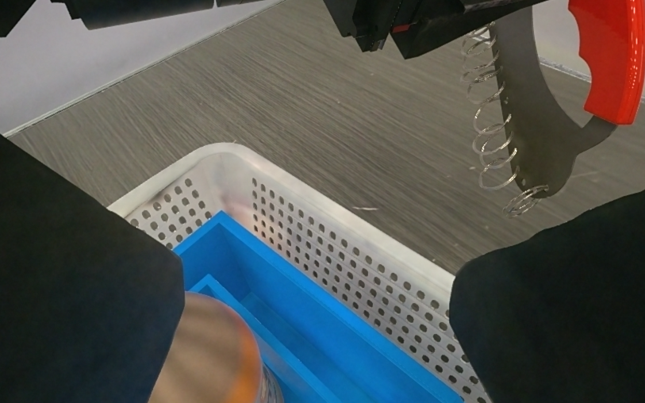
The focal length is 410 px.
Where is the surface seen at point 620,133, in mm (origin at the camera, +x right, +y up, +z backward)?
(312, 71, -458)

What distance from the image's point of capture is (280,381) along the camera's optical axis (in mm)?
305

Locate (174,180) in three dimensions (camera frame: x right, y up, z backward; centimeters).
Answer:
(-11.8, 1.7, -31.5)

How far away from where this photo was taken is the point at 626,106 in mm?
161

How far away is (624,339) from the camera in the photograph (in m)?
0.044

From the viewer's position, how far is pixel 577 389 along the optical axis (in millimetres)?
50

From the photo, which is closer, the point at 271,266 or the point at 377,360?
the point at 377,360

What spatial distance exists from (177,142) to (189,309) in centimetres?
36.9

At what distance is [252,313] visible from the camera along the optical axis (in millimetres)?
343

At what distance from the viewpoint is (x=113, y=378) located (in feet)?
0.164

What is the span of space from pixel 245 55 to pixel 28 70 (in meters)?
0.326

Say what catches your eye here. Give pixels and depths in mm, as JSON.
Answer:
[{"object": "white plastic basket", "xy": [228, 192], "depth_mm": 351}]

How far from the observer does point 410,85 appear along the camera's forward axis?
53.8 centimetres

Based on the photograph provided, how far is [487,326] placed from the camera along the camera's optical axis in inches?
2.75

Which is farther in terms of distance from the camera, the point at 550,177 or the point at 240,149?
the point at 240,149

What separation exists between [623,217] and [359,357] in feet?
0.756

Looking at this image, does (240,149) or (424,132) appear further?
(424,132)

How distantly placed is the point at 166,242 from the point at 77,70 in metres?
0.474
